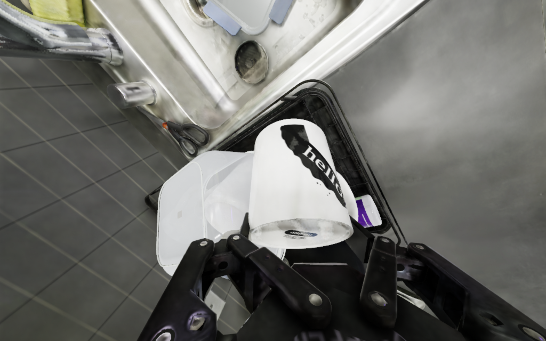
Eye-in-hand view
**What's the camera's distance to the black dish rack at (324, 97)?
(1) 18.0 cm
(2) 8.2 cm**
1

**Can you tell how far the faucet spout at (56, 32) is from the camera?
(1) 103.0 cm
(2) 62.4 cm
(3) 37.8 cm
(4) 22.9 cm**
4

**Distance between the spot at (346, 213) and the black dish rack at (324, 97) please
(1) 12.8 cm
(2) 7.2 cm**
1

**Please report the distance between the lens and the scissors at (179, 139).
(1) 3.6 cm
(2) 16.7 cm
(3) 7.7 cm
(4) 36.4 cm**
4

**What distance is the sink strainer at (247, 59) from the camera at?
(1) 63.8 cm
(2) 10.6 cm
(3) 35.0 cm
(4) 19.2 cm**
3

